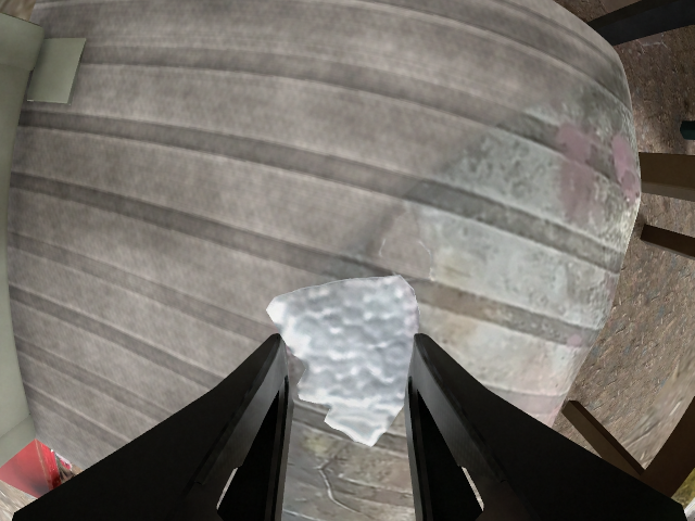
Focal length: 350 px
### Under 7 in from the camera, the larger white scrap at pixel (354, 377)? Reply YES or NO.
YES.

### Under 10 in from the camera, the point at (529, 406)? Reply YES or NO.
YES.

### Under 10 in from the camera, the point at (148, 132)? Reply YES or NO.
YES.

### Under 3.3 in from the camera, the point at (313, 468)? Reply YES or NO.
NO.

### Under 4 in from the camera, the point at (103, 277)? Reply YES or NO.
NO.

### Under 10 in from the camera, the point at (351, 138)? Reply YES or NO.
YES.

